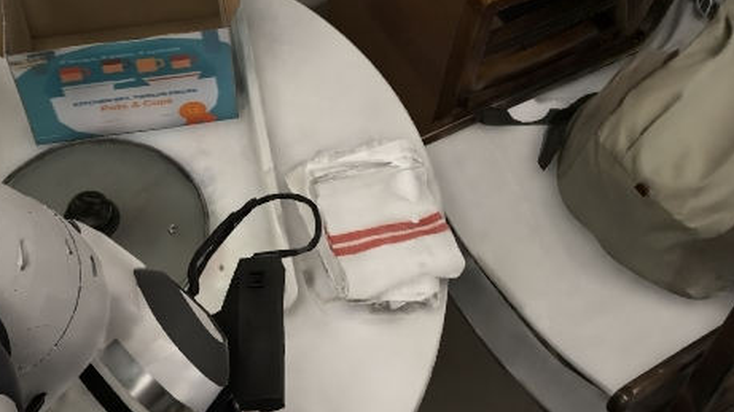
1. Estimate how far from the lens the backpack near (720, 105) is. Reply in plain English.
Estimated at 1.65 m.
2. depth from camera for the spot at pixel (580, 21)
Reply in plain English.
Its depth is about 1.97 m.
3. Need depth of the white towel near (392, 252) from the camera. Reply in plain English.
Roughly 1.50 m.
